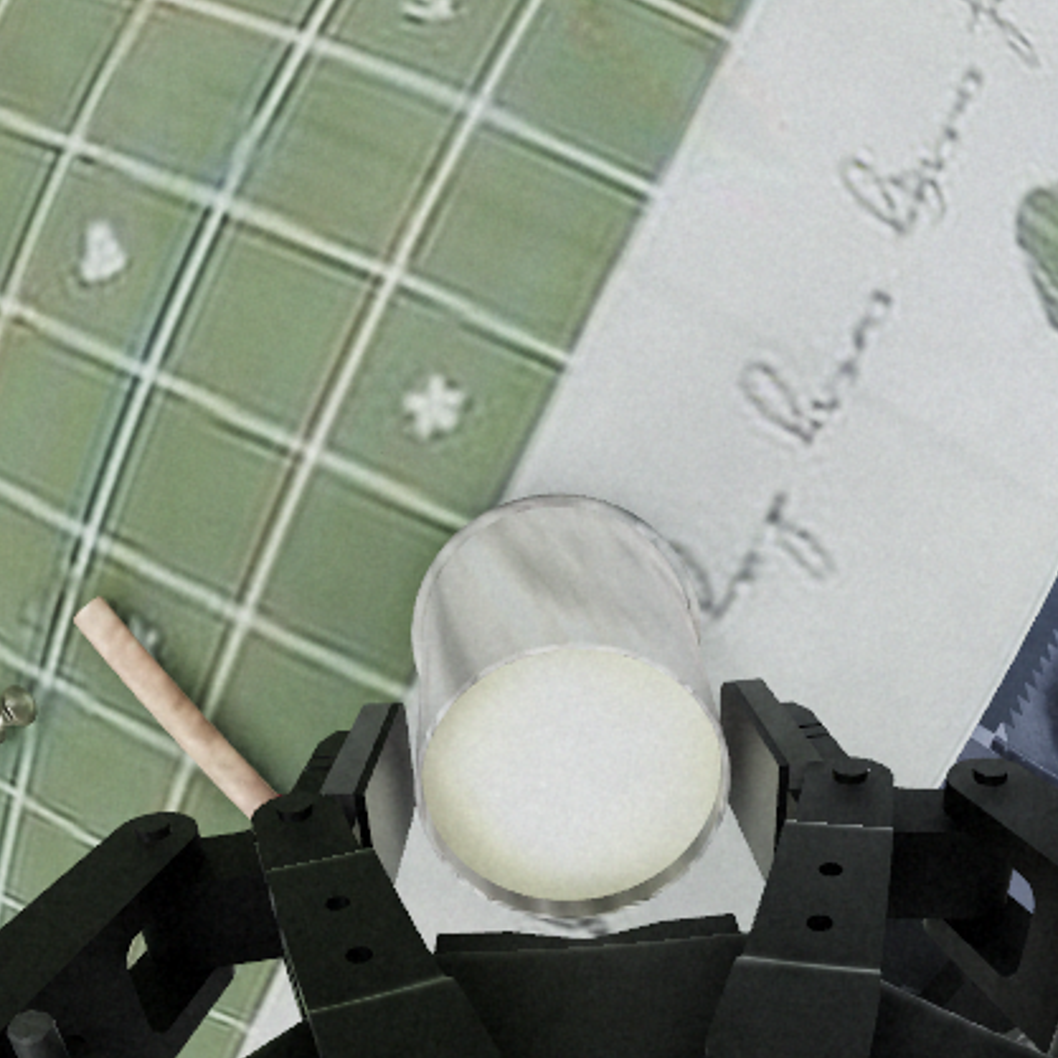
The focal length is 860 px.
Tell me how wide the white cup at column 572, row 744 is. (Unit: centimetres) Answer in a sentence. It's about 5 centimetres across.
